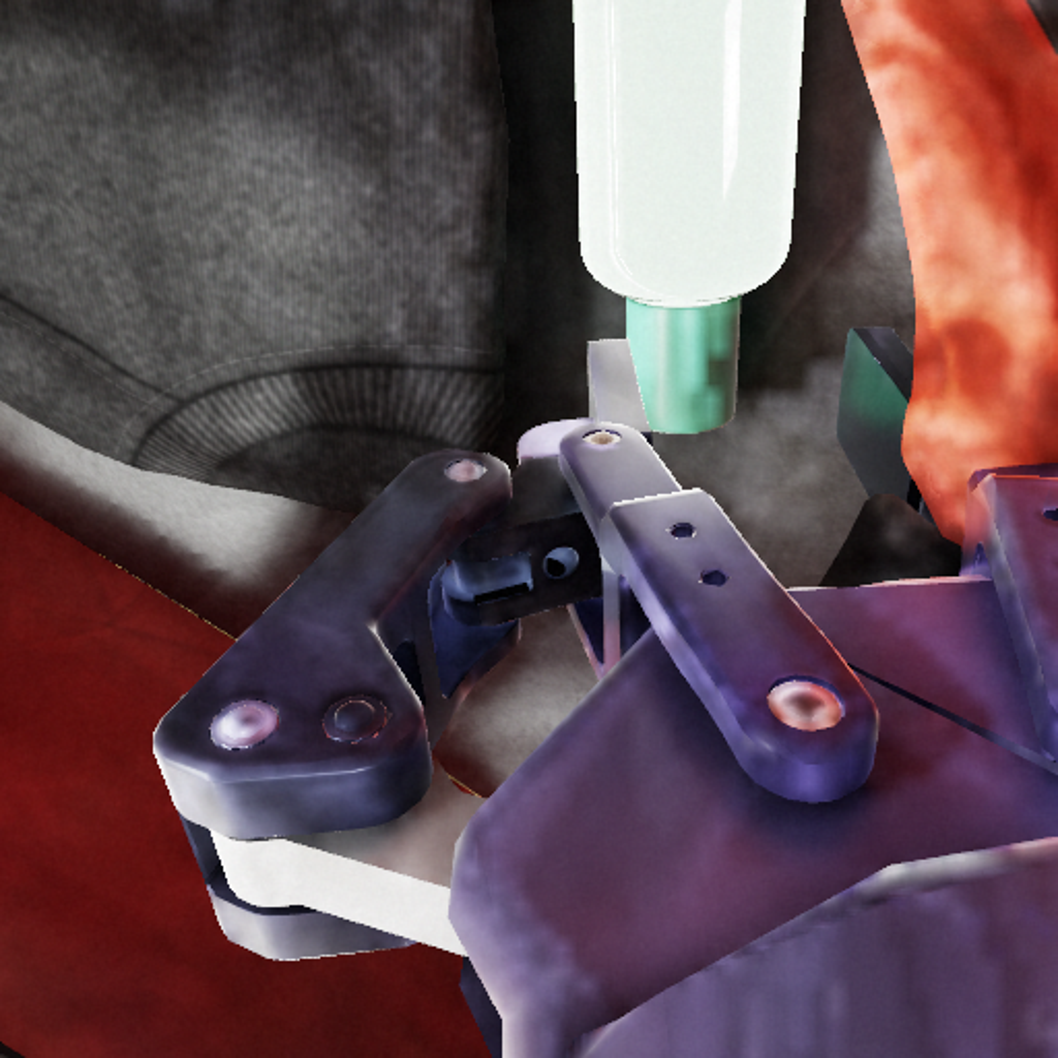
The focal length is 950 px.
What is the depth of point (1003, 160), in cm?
11.1
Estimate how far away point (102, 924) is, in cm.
19.3
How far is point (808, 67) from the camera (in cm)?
17.7
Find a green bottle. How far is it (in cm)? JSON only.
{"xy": [668, 118], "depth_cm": 16.3}
